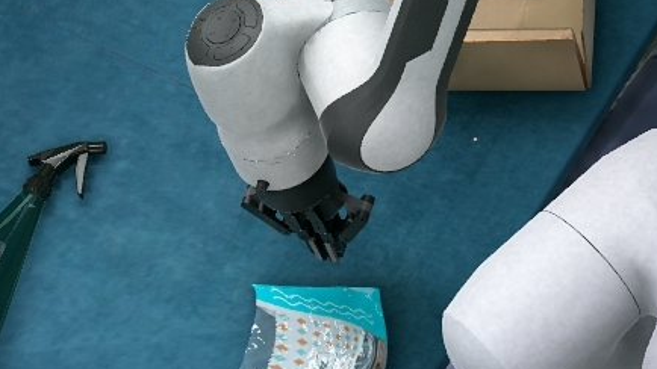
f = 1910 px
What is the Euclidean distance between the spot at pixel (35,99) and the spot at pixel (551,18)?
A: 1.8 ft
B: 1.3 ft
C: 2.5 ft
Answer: A
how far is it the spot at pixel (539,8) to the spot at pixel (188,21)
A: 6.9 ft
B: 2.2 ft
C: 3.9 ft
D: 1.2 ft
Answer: D
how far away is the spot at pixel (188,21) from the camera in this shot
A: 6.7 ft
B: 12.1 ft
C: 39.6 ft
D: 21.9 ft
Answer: A
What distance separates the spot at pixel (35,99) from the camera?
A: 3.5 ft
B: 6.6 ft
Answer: B
